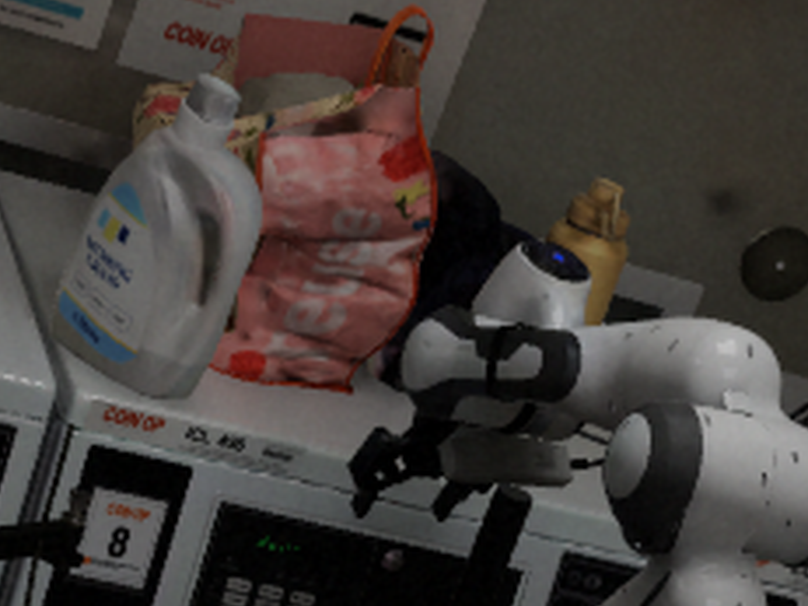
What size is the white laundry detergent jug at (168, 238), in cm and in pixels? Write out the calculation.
Real size ≈ 27.2 cm
Edges: (112, 380), (215, 122)
Size in pixels = sqrt((215 - 112)^2 + (380 - 122)^2) = 278 px
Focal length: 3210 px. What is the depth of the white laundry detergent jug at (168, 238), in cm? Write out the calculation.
Depth = focal length * real size / size in pixels = 3210 * 27.2 / 278 = 314.1 cm
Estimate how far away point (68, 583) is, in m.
3.13
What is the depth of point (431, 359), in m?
2.81
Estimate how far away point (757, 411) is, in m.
2.55
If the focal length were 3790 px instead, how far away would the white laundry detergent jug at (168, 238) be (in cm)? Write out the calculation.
Depth = focal length * real size / size in pixels = 3790 * 27.2 / 278 = 370.8 cm
